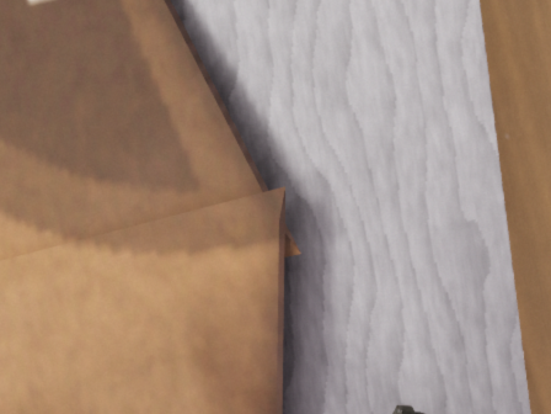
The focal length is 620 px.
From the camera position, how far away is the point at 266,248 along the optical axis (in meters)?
0.12

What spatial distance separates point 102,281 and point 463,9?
0.09 m

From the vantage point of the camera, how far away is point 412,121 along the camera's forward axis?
0.428 feet

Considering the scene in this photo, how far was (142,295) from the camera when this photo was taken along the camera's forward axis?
117 mm

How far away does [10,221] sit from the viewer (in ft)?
0.39

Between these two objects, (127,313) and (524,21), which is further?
(524,21)

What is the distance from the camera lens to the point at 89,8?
122mm

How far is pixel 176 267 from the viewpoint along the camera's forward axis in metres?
0.12

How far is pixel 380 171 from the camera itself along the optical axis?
131 mm

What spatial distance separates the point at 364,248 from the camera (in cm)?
13.1

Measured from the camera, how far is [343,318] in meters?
0.13

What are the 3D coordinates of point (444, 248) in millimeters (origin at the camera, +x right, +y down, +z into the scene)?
(35, 9, 132)

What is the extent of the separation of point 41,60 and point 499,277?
10.3 cm

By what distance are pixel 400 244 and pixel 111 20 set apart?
0.07 metres

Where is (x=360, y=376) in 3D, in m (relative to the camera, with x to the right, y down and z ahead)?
(0.018, 0.036, 0.132)

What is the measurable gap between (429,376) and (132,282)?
66 mm

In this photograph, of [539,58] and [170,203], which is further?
[539,58]

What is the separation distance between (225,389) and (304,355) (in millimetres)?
21

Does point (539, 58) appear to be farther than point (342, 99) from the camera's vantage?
Yes

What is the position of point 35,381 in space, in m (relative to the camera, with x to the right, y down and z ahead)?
(-0.047, 0.034, 0.117)

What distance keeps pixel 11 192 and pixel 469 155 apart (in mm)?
93
